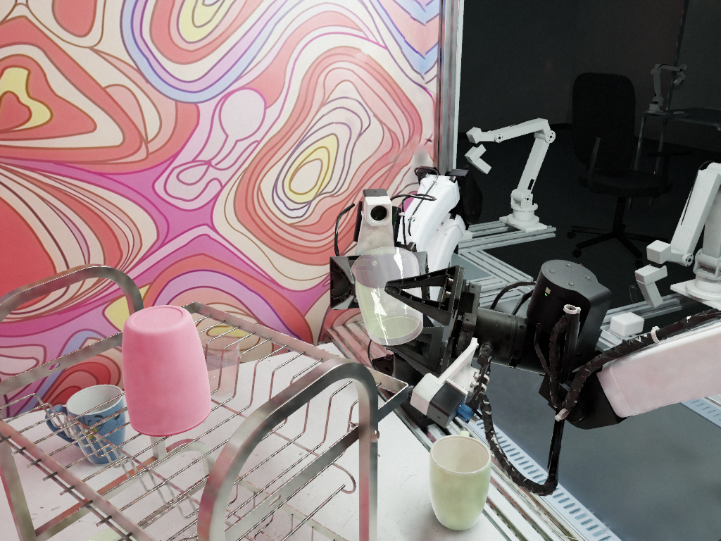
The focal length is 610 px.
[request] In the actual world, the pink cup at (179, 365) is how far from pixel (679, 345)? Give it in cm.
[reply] 43.2
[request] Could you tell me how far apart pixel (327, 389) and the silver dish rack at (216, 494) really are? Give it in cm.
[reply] 78.0
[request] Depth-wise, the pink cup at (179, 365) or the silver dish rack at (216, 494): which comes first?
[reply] silver dish rack
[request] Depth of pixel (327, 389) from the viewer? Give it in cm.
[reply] 112.1
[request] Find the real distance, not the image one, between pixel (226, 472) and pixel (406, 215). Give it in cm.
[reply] 69.0
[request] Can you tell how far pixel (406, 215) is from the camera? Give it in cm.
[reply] 99.1
